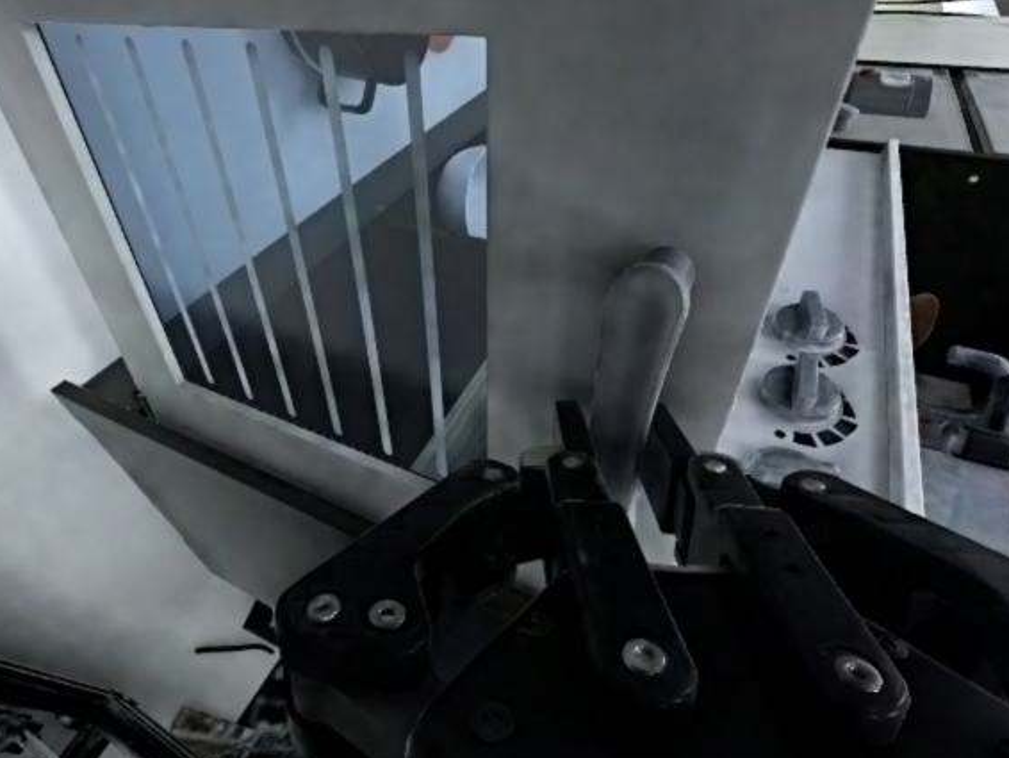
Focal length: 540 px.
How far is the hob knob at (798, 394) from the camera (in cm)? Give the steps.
Actual size: about 4.3 cm
Opposite edges: (783, 365), (815, 426)
Size in the image = sqrt((815 - 783)^2 + (426 - 365)^2) = 69 px
Distance from the camera = focal length * actual size / size in the image = 540 * 4.3 / 69 = 33.7 cm
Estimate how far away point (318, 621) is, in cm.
8.0
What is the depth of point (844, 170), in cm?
54.4
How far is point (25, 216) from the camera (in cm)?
34.2
